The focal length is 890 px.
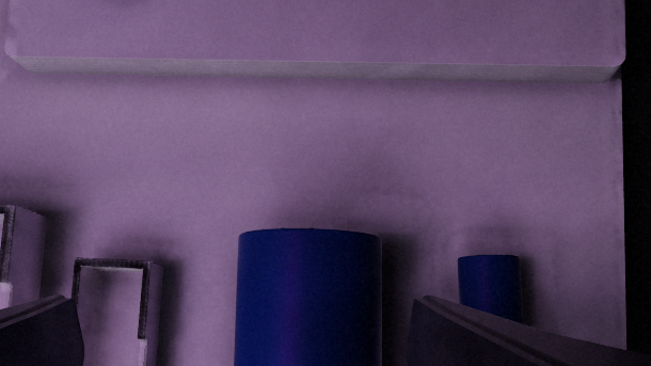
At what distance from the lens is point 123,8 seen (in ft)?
0.718

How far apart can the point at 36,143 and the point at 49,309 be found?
5.26 inches

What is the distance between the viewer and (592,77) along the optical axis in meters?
0.217

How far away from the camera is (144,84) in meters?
0.229

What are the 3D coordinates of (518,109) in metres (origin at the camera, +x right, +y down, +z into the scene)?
(0.047, -0.018, 0.222)

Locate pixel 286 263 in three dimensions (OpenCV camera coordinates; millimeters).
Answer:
(-8, 17, 186)

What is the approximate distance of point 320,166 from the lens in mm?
222

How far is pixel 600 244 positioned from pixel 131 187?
0.115m

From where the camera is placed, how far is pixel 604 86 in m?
0.222

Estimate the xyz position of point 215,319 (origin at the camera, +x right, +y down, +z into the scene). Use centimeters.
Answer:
(-2.7, 3.3, 21.7)

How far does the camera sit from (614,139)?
0.219 meters

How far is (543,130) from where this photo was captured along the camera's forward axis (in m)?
0.221

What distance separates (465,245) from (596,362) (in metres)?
0.150

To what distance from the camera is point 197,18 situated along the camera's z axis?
8.54 inches

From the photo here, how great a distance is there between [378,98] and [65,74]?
0.082 m

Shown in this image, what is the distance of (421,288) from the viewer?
0.708 feet

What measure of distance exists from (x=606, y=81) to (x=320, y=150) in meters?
0.072

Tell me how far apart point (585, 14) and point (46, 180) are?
0.139m
